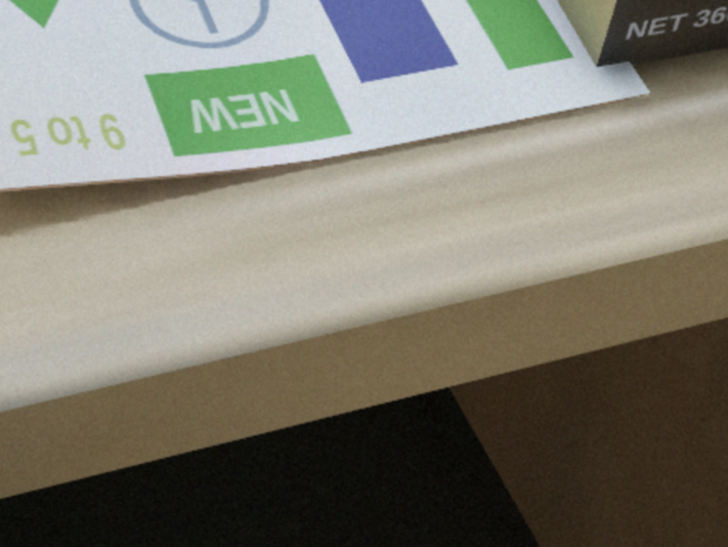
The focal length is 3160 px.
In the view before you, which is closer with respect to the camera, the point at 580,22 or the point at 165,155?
the point at 165,155

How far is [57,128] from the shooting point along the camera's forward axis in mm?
855

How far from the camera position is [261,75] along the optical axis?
89.3 cm

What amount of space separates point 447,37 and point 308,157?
0.222 feet

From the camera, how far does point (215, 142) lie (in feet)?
2.854

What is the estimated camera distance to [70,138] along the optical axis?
2.801 feet

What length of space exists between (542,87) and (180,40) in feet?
0.345

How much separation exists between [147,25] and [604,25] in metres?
0.131

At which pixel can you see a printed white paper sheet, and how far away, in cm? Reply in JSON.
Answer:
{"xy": [426, 32], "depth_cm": 91.6}

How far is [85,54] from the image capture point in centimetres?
88.0

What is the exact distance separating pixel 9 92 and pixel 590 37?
0.174 metres

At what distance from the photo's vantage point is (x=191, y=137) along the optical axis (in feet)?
2.850

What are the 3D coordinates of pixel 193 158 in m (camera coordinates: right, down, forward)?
(-0.046, -0.031, 0.863)

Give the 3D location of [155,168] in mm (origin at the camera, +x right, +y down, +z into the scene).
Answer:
(-56, -28, 856)

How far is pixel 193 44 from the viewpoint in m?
0.896

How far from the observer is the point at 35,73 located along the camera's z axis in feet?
2.849

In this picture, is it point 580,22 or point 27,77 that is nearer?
point 27,77
